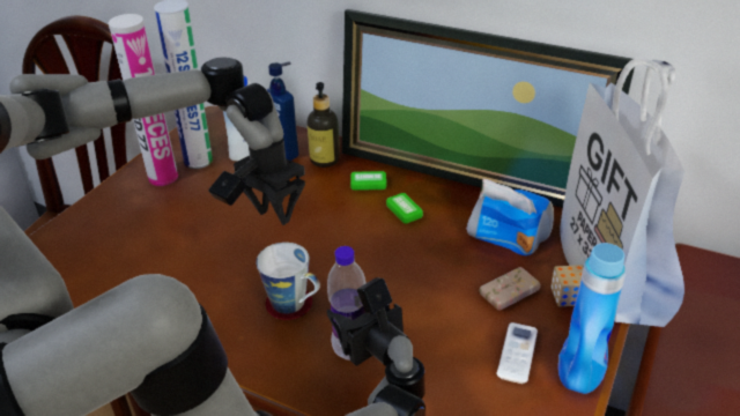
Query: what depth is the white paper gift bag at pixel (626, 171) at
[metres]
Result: 1.19 m
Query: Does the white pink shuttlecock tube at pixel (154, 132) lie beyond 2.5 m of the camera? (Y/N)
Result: N
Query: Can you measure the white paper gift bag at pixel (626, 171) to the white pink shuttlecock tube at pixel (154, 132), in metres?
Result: 0.97 m
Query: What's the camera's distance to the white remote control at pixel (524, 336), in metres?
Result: 1.28 m
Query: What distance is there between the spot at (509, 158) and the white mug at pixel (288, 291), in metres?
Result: 0.59 m
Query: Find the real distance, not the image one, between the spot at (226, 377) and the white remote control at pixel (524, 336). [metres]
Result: 0.73 m
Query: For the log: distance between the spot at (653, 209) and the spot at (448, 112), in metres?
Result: 0.56 m
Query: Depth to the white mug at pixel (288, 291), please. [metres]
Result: 1.30 m
